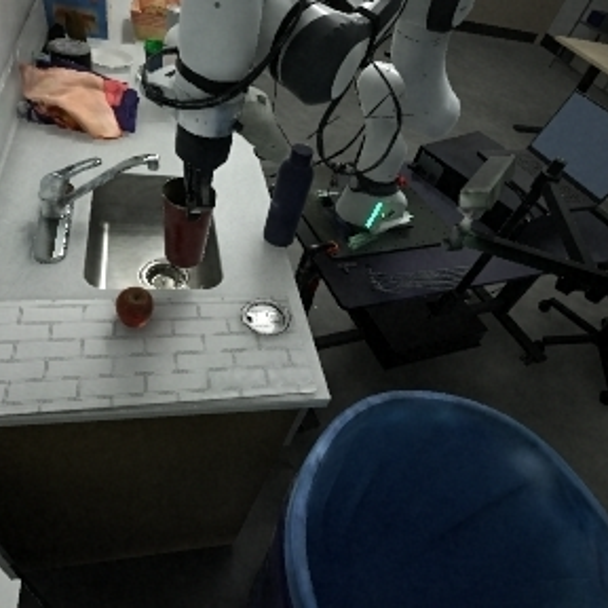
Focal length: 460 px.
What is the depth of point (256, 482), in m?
1.055
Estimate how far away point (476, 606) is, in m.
0.994
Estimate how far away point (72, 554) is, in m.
1.222
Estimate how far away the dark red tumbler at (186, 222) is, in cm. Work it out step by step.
Real size ≈ 7.8 cm
Edge pixels: (163, 222), (210, 222)
Apparent size = 210 - 163 = 47 px
Distance = focal length * real size / apparent size = 460 * 7.8 / 47 = 76.3 cm
